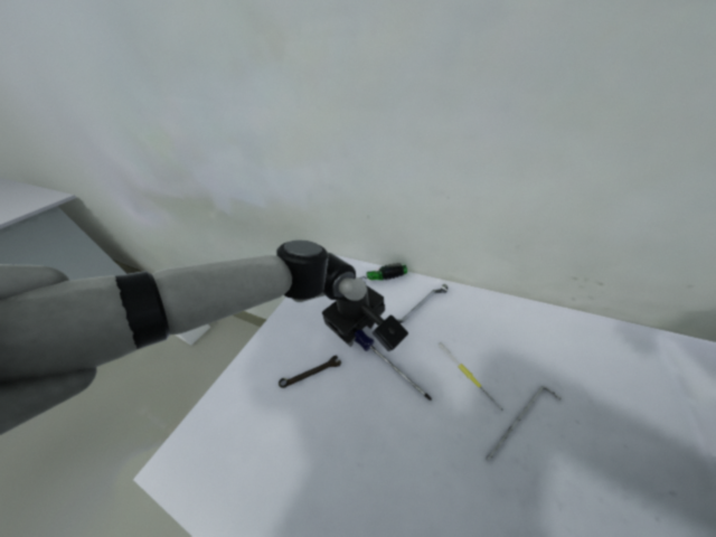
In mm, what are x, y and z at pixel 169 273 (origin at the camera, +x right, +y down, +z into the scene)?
(-164, 4, 215)

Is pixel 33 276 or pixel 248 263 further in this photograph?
pixel 248 263

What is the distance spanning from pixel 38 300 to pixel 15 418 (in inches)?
2.79

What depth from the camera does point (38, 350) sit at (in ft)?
0.509

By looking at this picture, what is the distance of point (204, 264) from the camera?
240mm

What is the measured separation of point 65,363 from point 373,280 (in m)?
0.545

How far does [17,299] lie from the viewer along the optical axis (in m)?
0.158

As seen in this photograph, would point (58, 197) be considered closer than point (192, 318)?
No

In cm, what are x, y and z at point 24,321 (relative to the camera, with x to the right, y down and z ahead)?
(-20.6, 3.3, 15.3)

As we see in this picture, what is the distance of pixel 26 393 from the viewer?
0.153 metres

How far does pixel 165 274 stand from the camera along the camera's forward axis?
0.213 metres

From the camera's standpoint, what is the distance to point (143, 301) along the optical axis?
19.2 centimetres

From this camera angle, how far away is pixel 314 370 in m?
0.496

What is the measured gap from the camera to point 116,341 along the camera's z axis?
18.2 centimetres

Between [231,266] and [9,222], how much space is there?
6.183ft

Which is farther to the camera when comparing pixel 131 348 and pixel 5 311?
pixel 131 348

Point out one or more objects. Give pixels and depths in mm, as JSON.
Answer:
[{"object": "dark brown combination wrench", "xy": [330, 363], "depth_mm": 505}]
